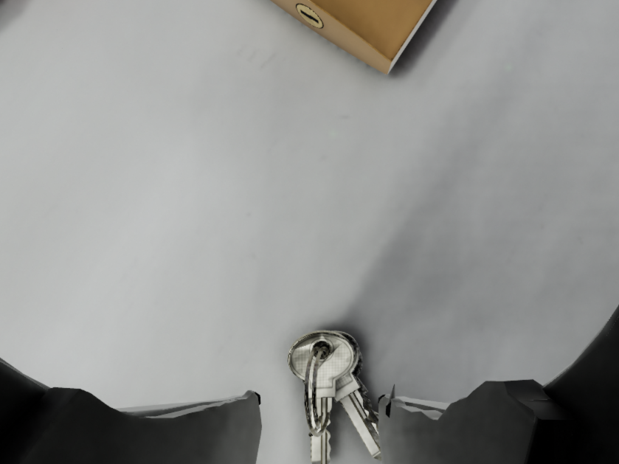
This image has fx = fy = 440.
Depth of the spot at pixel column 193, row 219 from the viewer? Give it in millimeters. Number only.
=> 144
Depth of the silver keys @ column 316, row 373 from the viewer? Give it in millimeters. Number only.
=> 119
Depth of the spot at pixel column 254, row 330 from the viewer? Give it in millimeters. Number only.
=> 142
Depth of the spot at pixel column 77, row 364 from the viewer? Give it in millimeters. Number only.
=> 145
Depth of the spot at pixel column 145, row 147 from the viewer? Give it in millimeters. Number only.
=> 145
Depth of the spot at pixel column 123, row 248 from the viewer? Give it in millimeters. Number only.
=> 145
